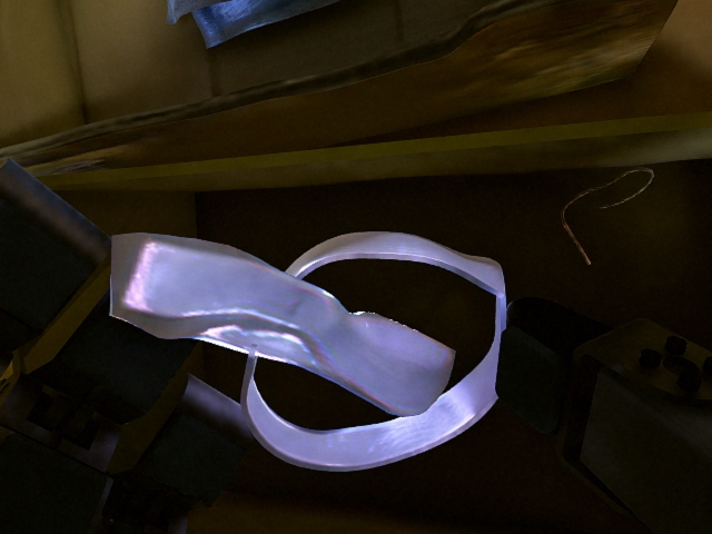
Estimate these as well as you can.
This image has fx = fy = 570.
(1) Measure the surface at (x=646, y=308) to the surface at (x=666, y=177), straight line. (in millimeters) Digits only.
Solution: 42
(2) Please tell me the depth of the surface at (x=176, y=507) as seen from the camera. (in millimeters) Digits only.
Solution: 151
(3) Which is the closer of the two, the surface at (x=180, y=25) or the surface at (x=666, y=177)?
Solution: surface at (x=666, y=177)
(4) What distance is the surface at (x=447, y=85) from the camera at in millimeters? Digits only.
Solution: 156
